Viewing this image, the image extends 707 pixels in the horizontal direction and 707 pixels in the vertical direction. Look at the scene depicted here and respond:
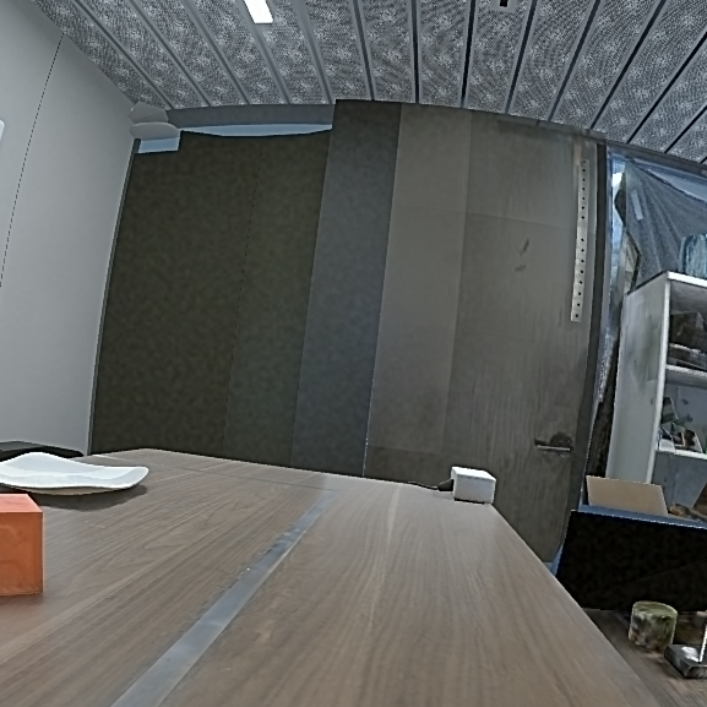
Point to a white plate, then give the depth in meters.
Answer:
[33,478], 0.606 meters

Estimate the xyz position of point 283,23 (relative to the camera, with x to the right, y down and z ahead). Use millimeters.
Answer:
(-247, -1272, 1828)

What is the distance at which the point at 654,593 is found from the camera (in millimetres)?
700

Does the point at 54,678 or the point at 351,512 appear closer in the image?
the point at 54,678

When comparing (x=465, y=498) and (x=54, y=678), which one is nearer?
(x=54, y=678)

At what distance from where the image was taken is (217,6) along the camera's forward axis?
1719 millimetres

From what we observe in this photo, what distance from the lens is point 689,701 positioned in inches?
17.02

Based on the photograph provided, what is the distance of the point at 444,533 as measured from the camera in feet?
2.057

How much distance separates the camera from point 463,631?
0.318 meters

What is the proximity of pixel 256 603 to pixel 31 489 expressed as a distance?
335 mm

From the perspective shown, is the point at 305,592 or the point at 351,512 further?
the point at 351,512

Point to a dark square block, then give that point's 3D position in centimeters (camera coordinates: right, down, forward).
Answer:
(705,661), at (44.9, 35.7, 50.2)

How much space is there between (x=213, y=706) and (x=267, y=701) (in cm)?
2.6

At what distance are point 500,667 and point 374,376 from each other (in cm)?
194.5

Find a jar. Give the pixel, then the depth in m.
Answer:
(656, 619), 0.587 m

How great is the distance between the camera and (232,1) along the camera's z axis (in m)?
1.693

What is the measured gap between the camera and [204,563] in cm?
40.0

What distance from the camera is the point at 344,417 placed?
7.225 ft

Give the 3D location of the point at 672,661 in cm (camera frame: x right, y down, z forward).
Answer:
(41.6, 37.0, 53.3)

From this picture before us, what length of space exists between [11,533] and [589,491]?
1.232 meters
